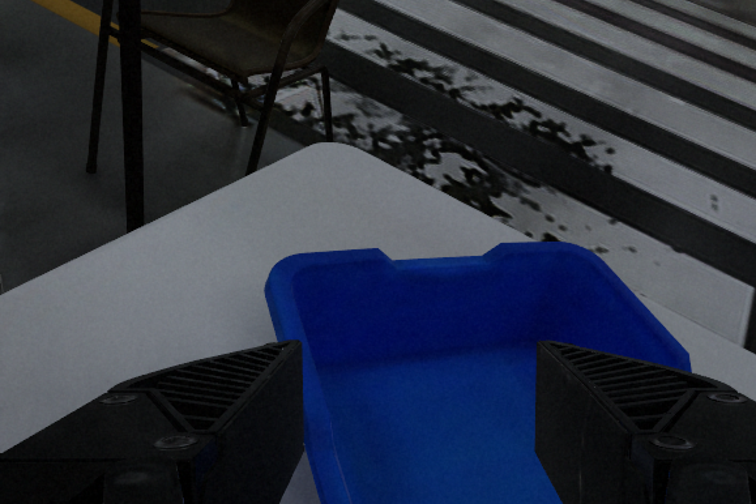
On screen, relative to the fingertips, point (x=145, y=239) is higher.
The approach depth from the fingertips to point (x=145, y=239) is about 32.5 centimetres.
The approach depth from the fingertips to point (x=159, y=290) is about 28.6 centimetres.
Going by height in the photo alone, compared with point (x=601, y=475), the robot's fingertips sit higher.
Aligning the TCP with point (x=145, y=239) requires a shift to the left.
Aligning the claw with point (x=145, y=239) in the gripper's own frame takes 19.8 centimetres to the left and 2.0 centimetres up.
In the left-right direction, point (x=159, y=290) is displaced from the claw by 17.4 centimetres to the left.
